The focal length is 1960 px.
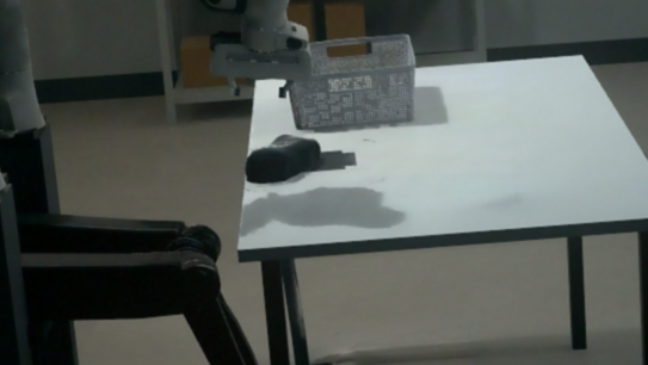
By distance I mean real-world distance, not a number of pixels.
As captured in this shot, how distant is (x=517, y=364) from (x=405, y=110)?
3.025 feet

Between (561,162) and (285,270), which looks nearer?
(561,162)

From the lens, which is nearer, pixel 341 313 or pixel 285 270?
pixel 285 270

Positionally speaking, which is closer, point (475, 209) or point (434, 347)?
point (475, 209)

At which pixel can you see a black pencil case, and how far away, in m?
(303, 155), 4.003 m

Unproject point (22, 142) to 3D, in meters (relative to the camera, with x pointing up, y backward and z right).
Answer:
(0.090, -4.447, -0.683)

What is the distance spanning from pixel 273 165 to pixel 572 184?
602 millimetres

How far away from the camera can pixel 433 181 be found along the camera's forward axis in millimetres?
3861

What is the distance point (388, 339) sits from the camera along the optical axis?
5.165m

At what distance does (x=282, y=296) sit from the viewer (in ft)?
12.050

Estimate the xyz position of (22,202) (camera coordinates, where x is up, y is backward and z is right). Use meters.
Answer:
(-0.045, -4.487, -0.689)

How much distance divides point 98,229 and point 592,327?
1.435 metres

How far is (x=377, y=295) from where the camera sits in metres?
5.502

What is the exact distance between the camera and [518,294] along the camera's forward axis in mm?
5420

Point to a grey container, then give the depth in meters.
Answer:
(320, 110), 4.309 meters

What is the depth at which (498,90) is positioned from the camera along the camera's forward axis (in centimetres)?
453.9

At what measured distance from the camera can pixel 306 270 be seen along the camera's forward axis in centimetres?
576.0

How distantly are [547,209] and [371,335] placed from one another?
1633mm

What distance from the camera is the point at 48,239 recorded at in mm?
4428
